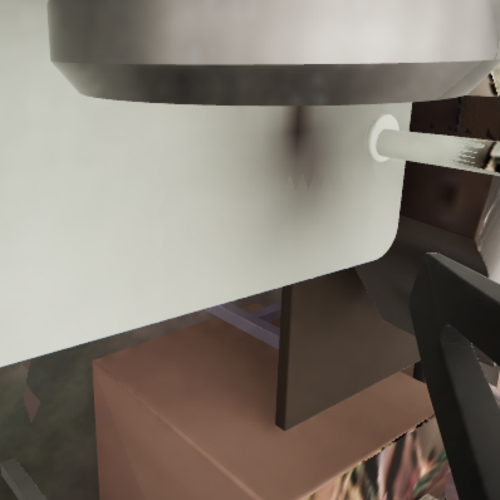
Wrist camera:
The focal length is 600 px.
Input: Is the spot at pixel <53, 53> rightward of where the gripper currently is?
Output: no
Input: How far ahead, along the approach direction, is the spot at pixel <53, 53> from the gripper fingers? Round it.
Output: 1 centimeter.
